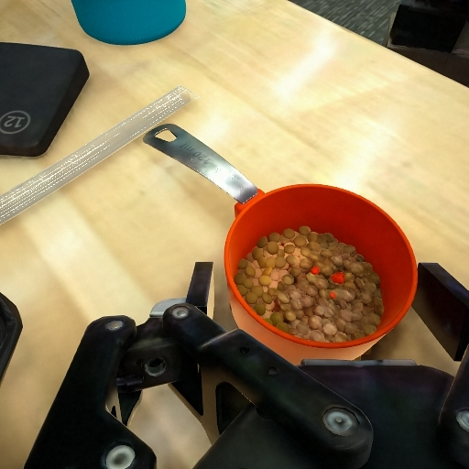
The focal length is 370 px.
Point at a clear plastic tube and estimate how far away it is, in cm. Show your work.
Location: (101, 145)
Opposite edges: (89, 142), (101, 161)
Span in the image = sqrt((101 - 89)^2 + (161 - 142)^2) = 22 px
Real span: about 1.3 cm
Distance from the camera = focal length * real span / span in the image = 370 * 1.3 / 22 = 21.9 cm
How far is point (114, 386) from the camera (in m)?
0.090
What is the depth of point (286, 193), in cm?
16.2
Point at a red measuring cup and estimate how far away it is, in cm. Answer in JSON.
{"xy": [258, 217], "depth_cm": 16.5}
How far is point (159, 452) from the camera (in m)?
0.136
